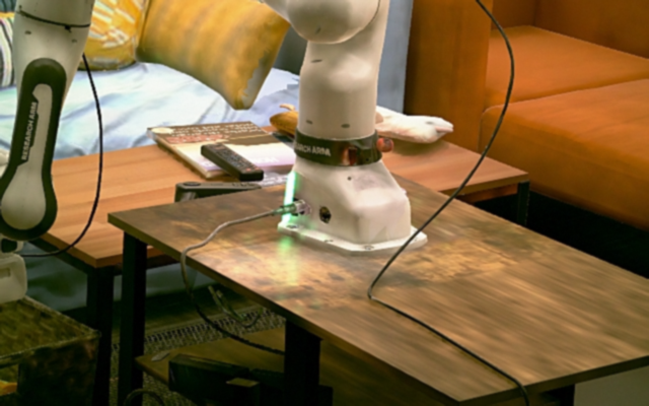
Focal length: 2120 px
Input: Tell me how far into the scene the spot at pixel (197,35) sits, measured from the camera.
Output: Depth: 4.23 meters.
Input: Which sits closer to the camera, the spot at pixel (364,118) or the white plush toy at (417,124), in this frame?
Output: I'd say the spot at pixel (364,118).
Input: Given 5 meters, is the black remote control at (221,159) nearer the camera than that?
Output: yep
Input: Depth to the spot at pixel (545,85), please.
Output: The spot at pixel (545,85) sits about 4.58 meters away.
